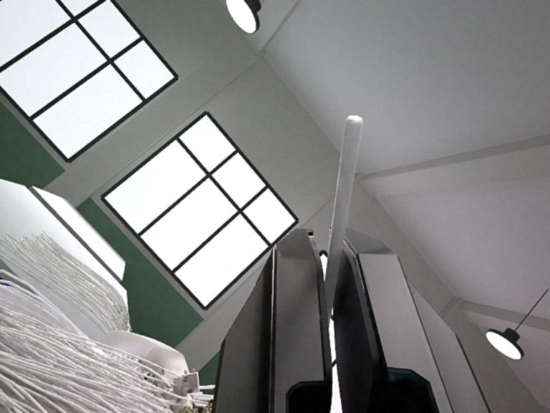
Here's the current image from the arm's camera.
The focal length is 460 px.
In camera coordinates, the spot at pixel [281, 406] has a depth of 5.5 cm.
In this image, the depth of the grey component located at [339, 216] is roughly 7.7 cm.
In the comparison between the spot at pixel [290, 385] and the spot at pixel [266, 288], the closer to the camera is the spot at pixel [290, 385].
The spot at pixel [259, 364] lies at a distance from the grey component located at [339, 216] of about 2.7 cm.
